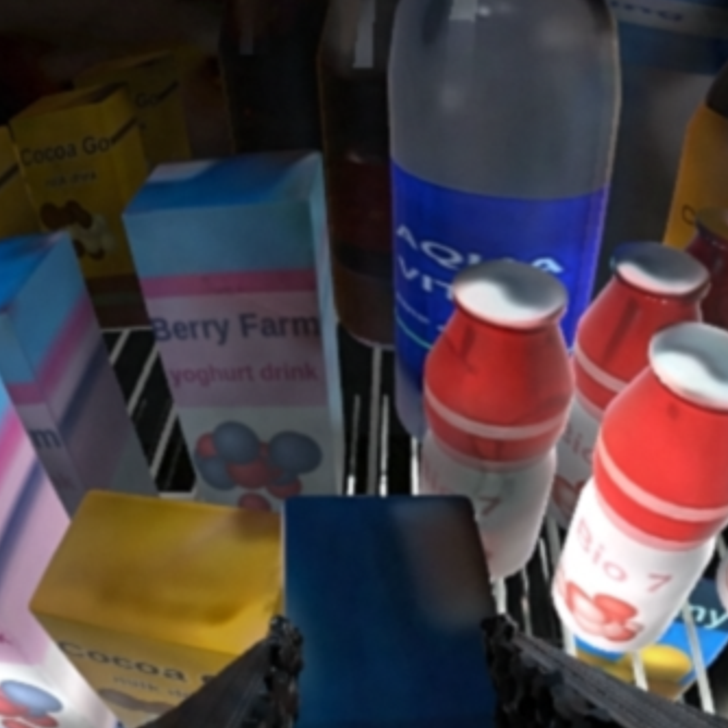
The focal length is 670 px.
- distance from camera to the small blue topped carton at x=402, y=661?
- approximately 75 millimeters
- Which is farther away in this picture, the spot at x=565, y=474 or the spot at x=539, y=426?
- the spot at x=565, y=474
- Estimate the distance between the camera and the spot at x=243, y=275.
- approximately 165 millimeters
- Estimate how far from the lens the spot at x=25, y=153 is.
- approximately 267 millimeters
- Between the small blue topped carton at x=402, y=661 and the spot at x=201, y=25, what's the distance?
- approximately 375 millimeters
